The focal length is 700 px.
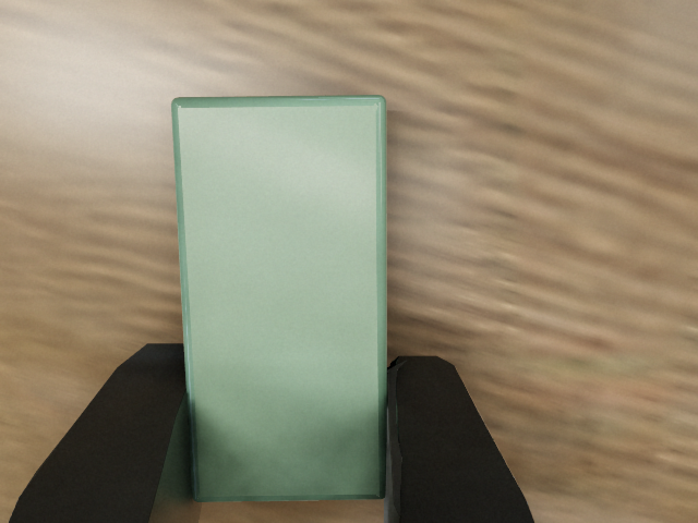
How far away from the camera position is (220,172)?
97 mm

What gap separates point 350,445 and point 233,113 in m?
0.05

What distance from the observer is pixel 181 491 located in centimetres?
10.1

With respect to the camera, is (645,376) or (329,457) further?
(645,376)

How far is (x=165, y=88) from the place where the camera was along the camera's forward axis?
0.423ft

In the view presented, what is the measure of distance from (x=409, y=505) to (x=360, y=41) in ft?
0.27

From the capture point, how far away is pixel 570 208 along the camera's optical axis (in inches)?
5.22

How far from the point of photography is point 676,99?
5.08 inches

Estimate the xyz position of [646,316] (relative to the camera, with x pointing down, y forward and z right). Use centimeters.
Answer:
(1.1, 13.6, 5.8)

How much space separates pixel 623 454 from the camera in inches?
5.58

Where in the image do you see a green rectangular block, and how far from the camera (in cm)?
(253, 168), 9.7 cm

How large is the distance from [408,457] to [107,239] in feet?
0.25

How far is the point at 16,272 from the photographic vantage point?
0.444ft

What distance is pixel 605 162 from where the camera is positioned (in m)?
0.13

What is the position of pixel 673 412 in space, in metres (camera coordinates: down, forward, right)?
(0.030, 0.140, 0.065)

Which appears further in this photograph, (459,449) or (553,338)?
(553,338)
